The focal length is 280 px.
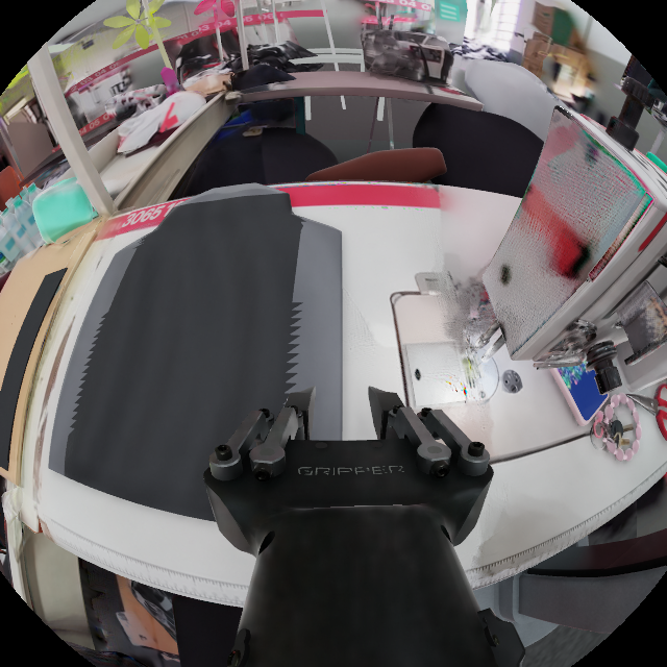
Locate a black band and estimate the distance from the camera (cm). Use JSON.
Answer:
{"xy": [24, 347], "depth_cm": 24.5}

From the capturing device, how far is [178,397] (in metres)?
0.23

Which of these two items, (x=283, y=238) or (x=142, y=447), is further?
(x=283, y=238)

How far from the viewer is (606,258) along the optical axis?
68mm

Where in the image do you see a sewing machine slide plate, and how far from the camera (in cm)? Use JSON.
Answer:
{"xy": [447, 380], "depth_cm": 24.1}

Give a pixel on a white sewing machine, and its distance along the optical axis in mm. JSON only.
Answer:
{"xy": [548, 264], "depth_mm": 104}

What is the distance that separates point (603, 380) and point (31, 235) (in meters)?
1.15

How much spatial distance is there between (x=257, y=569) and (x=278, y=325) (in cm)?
23.1

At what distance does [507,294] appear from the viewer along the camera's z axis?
0.470ft

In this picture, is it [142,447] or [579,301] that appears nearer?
[579,301]

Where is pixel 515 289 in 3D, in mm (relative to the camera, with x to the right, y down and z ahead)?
(102, -25, 135)

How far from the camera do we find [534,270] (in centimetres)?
11.6

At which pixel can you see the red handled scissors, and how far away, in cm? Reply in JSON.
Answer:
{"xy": [645, 400], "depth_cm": 20.8}

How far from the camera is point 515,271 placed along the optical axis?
133mm

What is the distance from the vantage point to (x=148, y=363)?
9.57 inches

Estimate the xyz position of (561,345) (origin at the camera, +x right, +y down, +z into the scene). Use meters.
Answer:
(0.127, 0.007, 0.121)

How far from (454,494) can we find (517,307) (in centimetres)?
11.4

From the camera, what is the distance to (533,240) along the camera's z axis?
11.3 centimetres

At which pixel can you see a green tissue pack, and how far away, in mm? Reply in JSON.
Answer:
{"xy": [65, 211], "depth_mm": 334}

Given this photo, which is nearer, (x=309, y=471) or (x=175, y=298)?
(x=309, y=471)

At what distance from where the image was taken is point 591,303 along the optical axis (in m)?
0.09

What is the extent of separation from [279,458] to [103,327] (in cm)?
32.5
